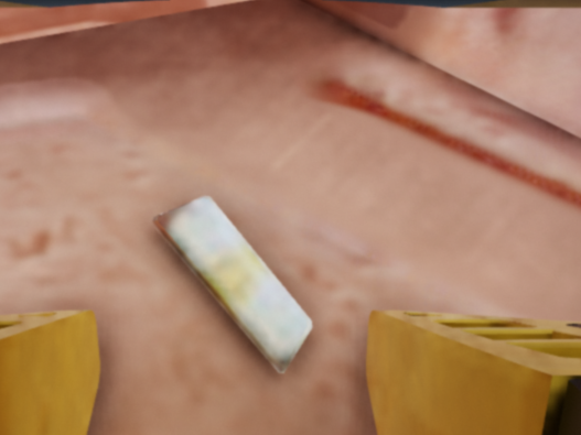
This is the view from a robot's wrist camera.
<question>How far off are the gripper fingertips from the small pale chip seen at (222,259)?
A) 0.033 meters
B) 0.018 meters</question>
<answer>B</answer>
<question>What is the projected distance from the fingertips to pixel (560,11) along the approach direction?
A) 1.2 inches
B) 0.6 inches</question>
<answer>A</answer>
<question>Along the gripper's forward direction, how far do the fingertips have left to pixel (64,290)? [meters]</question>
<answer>0.016 meters</answer>
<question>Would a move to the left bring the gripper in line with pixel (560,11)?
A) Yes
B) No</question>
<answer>B</answer>
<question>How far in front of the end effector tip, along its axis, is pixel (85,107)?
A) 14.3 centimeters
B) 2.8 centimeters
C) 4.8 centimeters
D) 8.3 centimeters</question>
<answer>C</answer>
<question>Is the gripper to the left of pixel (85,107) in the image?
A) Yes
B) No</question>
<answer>B</answer>
